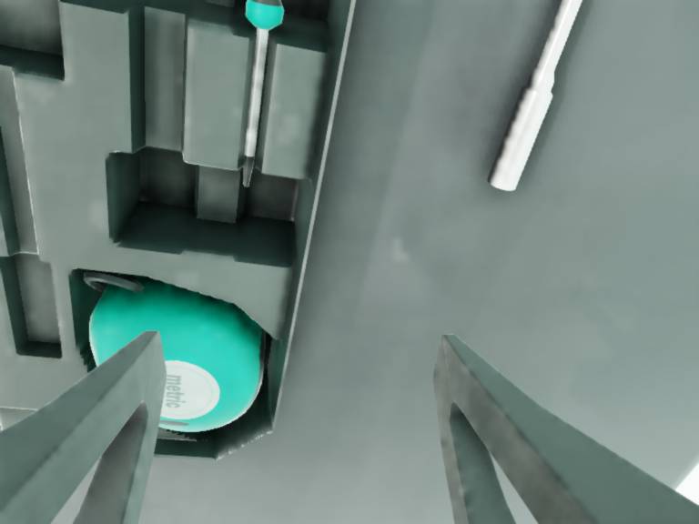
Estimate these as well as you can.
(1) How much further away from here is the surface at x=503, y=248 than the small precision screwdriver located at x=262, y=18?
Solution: 81mm
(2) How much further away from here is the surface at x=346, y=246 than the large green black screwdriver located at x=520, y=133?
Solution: 38mm
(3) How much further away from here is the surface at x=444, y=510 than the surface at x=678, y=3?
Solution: 151mm
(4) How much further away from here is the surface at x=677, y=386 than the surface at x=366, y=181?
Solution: 75mm
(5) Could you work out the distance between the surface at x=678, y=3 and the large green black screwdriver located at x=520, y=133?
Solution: 62mm
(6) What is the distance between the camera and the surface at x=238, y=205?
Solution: 182mm
